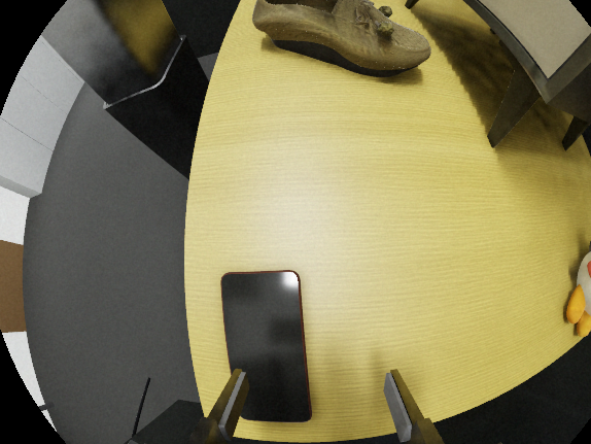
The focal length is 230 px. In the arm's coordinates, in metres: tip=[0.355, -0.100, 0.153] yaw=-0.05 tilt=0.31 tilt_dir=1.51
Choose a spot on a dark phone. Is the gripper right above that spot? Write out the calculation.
Dark phone: pixel (280, 364)
Where the gripper would land: (316, 343)
Error right in the image: about -0.031 m
Error up in the image: about -0.019 m
Image right, in the arm's axes = (cos(yaw), sin(yaw)) = (cos(-0.05), sin(-0.05)) = (0.999, -0.050)
Image up, in the arm's axes = (-sin(yaw), cos(yaw)) = (0.050, 0.999)
Move = error right * image right + error up * image up = -0.031 * (0.999, -0.050) + (-0.019) * (0.050, 0.999) = (-0.032, -0.017) m
Target = tip + move = (0.355, -0.100) + (-0.032, -0.017) = (0.323, -0.117) m
Length of the move = sqrt((-0.032)^2 + (-0.017)^2) = 0.036 m
Lined up (within 0.02 m)? 0.036 >= 0.02, so no
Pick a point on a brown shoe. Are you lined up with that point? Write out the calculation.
Brown shoe: pixel (304, 31)
Where the gripper would land: (316, 343)
Error right in the image: about -0.015 m
Error up in the image: about 0.336 m
Image right, in the arm's axes = (cos(yaw), sin(yaw)) = (cos(-0.05), sin(-0.05)) = (0.999, -0.050)
Image up, in the arm's axes = (-sin(yaw), cos(yaw)) = (0.050, 0.999)
Move = error right * image right + error up * image up = -0.015 * (0.999, -0.050) + 0.336 * (0.050, 0.999) = (0.002, 0.336) m
Target = tip + move = (0.355, -0.100) + (0.002, 0.336) = (0.357, 0.236) m
Length of the move = sqrt(0.002^2 + 0.336^2) = 0.336 m
Lined up (within 0.02 m)? 0.336 >= 0.02, so no
